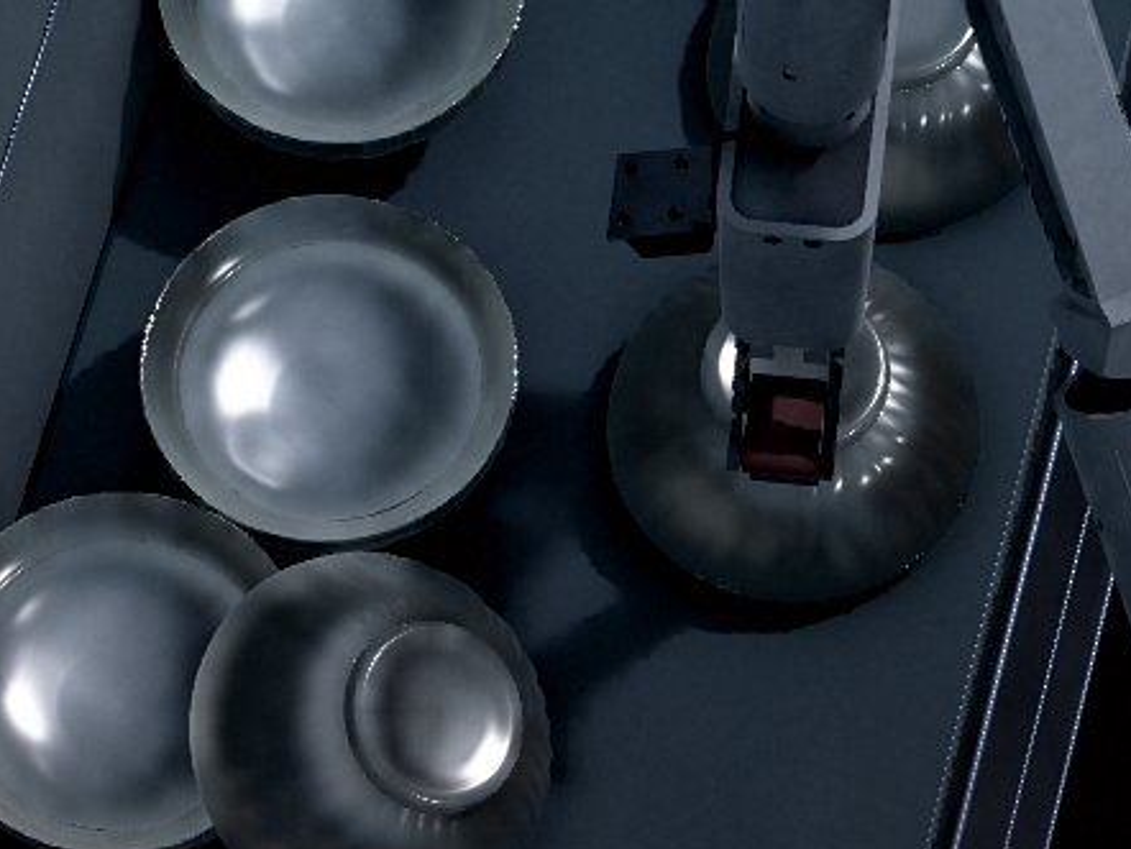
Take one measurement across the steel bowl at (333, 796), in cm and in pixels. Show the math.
Real size ≈ 10.8 cm
Edge pixels: (211, 820), (529, 661)
Size in the image = √((529 − 211)² + (820 − 661)²) = 356 px
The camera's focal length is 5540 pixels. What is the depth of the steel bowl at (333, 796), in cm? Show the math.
Depth = focal length × real size / size in the image = 5540 × 10.8 / 356 = 168.1 cm
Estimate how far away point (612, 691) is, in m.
1.71
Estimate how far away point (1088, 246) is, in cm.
141.9
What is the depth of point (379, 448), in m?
1.72
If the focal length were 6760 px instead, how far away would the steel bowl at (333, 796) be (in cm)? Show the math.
Depth = focal length × real size / size in the image = 6760 × 10.8 / 356 = 205.1 cm
